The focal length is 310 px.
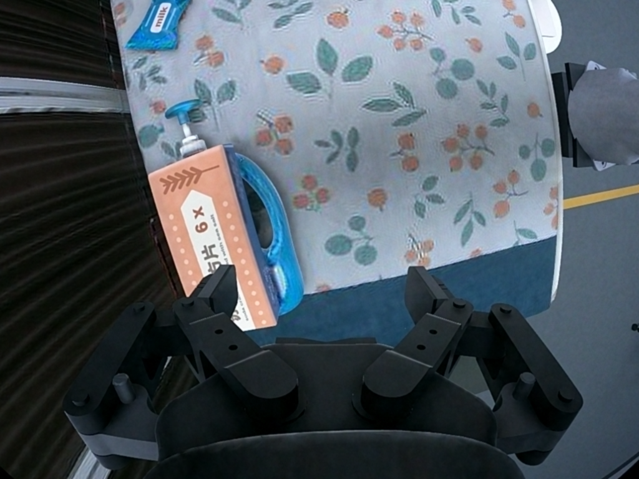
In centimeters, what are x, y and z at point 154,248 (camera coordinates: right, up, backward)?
(-37.3, -2.0, -64.2)

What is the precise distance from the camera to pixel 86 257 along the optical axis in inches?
16.75

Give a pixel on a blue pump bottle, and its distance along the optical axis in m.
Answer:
(287, 269), 0.373 m

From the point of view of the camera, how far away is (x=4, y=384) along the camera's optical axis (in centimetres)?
20.6

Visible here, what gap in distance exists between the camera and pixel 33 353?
26.7cm

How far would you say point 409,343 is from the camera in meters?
0.079

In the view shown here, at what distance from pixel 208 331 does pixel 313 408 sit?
38 millimetres

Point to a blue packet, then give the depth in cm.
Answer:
[159,34], 31.4 cm

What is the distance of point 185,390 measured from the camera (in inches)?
20.94

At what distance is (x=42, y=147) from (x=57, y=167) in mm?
44

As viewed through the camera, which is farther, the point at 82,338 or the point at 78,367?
the point at 82,338

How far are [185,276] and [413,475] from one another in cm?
34.7

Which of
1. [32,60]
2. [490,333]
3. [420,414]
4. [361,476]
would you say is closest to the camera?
[361,476]

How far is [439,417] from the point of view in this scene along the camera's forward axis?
60 mm

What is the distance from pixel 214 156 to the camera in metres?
0.293

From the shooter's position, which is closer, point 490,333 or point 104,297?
point 490,333

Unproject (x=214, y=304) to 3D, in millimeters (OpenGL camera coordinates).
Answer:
(-41, -26, -117)

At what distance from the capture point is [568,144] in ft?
1.229

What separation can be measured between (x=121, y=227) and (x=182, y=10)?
1.383 ft
